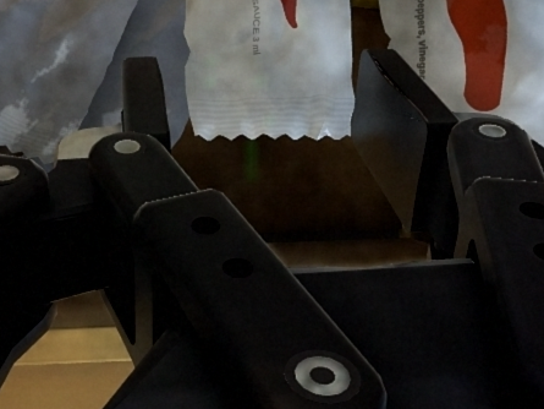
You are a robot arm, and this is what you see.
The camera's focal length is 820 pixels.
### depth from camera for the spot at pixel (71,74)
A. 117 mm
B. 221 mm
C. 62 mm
B

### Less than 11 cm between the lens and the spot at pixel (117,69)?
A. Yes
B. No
B

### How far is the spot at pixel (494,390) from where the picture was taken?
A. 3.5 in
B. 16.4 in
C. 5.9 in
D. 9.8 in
A

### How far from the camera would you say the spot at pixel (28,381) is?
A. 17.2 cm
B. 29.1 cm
A

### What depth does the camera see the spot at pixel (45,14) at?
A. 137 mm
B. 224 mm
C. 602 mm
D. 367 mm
B

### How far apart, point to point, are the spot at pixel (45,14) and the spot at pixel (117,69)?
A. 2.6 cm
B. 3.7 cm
A

